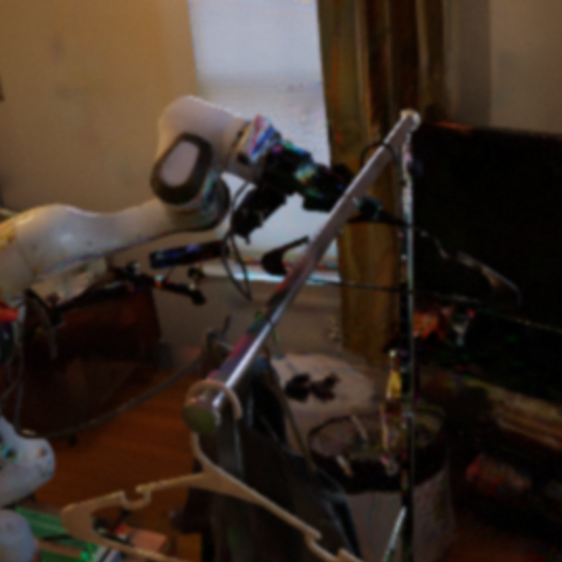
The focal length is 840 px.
How far does the point at <498, 329> lie from the point of view of this shot? Reply in plain English.
Approximately 282 cm.
What's nearer the camera in this picture, the metal clothes rack at <404, 523> or the dark clothes hanger at <506, 297>? Reply in plain English.
That's the dark clothes hanger.
i need the depth for the point at <258, 406>
Reply in plain English.
The point at <258, 406> sits about 101 cm away.
is the point at <205, 412> more distant from the lens than the point at <356, 462>
Yes or no?
no
I'd like the distance from the camera to the point at <500, 349>. Reply in plain English.
Close to 270 cm.
Range to the point at <249, 341>? Reply in plain English.
About 79 cm.
Compute the depth of the point at <216, 387> in camera coordinates. Reply in plain English.
Looks like 72 cm.
How distant is the point at <498, 329> from the point at <258, 406>? Reply in plain English.
That's roughly 195 cm.
